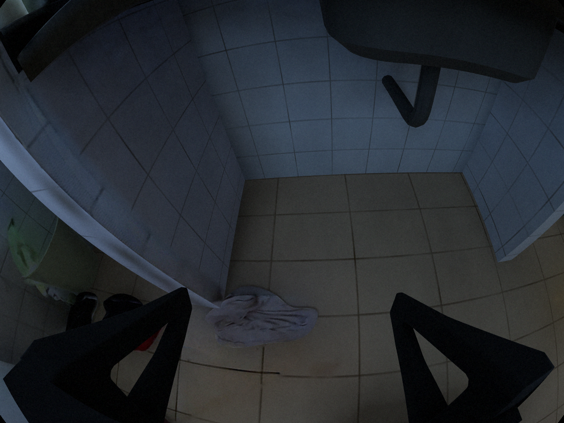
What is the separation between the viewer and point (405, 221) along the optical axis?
33.21 inches

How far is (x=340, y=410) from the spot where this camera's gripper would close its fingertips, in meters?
0.706

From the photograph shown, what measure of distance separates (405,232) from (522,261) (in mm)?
591

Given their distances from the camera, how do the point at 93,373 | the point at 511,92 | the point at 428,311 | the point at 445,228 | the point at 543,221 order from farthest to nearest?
1. the point at 445,228
2. the point at 511,92
3. the point at 543,221
4. the point at 428,311
5. the point at 93,373

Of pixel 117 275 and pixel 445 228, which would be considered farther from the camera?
pixel 117 275

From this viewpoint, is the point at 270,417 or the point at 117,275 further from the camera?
the point at 117,275

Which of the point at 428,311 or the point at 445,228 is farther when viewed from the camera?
the point at 445,228

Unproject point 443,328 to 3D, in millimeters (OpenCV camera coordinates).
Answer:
(54, 39, 61)

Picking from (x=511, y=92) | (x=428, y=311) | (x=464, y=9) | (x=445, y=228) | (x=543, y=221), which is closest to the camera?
(x=428, y=311)

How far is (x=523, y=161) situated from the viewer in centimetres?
49.7

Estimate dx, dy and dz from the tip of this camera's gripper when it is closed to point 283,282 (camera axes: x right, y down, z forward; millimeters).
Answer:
(2, 199, 687)

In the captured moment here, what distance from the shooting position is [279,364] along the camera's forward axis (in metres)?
0.636

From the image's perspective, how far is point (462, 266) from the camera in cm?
69.4

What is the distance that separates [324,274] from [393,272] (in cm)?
24.1

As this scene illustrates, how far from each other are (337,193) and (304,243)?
0.864 ft

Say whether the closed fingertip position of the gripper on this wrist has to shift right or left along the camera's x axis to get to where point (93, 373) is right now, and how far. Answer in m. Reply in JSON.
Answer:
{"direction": "left", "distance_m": 0.055}

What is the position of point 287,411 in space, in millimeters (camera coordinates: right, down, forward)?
(16, 598, 543)

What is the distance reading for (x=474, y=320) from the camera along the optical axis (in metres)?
0.577

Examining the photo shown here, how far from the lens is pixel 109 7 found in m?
0.110

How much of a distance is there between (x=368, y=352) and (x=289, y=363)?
243 millimetres

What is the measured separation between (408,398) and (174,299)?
11.0cm

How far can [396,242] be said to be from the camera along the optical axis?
80.3 cm

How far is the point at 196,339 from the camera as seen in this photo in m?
0.711

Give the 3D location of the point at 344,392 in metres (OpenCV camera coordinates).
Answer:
(0.185, 0.537, 0.554)

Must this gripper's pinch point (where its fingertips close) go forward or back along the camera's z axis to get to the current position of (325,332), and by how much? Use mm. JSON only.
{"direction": "forward", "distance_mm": 569}

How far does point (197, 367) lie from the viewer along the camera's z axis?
0.651m

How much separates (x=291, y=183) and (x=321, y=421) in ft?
2.999
